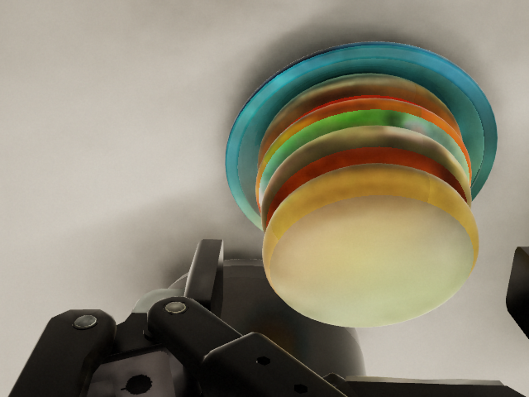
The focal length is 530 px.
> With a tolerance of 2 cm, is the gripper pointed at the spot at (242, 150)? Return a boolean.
false
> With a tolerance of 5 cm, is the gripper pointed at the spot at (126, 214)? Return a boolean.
false
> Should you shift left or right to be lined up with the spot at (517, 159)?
right
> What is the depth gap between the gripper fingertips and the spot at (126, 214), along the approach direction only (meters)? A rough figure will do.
0.06 m
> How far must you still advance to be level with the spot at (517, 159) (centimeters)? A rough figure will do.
5 cm
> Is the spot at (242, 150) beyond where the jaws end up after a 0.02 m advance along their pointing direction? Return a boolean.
true
